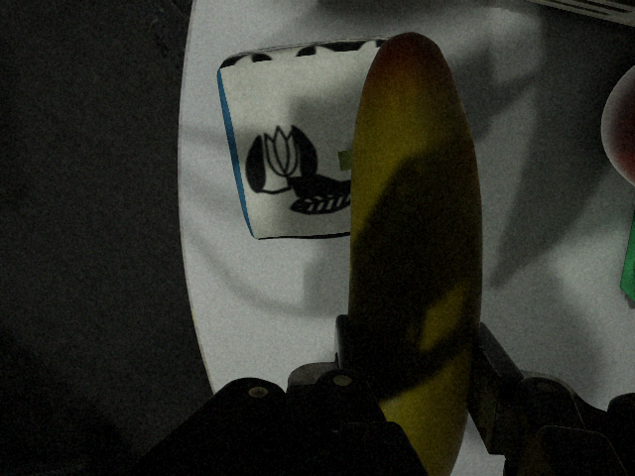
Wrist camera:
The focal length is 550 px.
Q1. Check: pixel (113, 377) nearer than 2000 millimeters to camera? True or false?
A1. True

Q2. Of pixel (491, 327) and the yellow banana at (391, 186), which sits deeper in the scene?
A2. pixel (491, 327)

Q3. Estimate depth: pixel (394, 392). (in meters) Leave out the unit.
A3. 0.149

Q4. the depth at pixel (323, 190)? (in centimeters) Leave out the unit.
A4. 23.9

